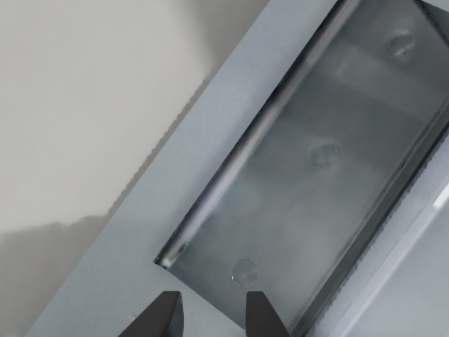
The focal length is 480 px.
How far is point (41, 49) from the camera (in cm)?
14.7
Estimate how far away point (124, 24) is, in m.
0.167
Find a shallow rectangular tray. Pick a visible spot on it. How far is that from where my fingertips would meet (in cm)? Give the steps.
Where the fingertips would meet: at (214, 307), depth ≈ 11.4 cm
Shallow rectangular tray: at (325, 133), depth ≈ 19.6 cm
Ahead = object depth − fingertip depth = 19.6 − 11.4 = 8.2 cm
Right of the fingertips ≈ 3.8 cm
Down from the fingertips ≈ -5.9 cm
Distance = √(ahead² + right² + down²) = √(8.2² + 3.8² + (-5.9)²) = 10.8 cm
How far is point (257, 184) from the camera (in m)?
0.198
